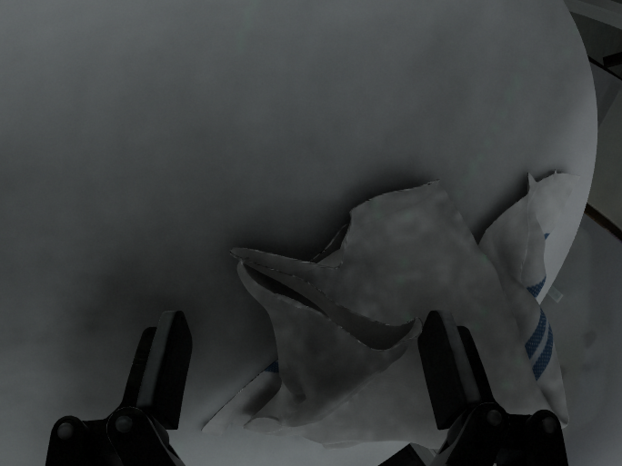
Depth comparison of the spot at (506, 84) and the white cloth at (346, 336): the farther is the spot at (506, 84).
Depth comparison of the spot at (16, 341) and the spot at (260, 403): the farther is the spot at (260, 403).
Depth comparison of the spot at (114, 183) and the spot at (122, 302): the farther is the spot at (122, 302).
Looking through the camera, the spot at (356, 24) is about 0.103m away.
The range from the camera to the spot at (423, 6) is 0.110m.
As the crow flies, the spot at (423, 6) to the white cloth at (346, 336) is 0.115m.
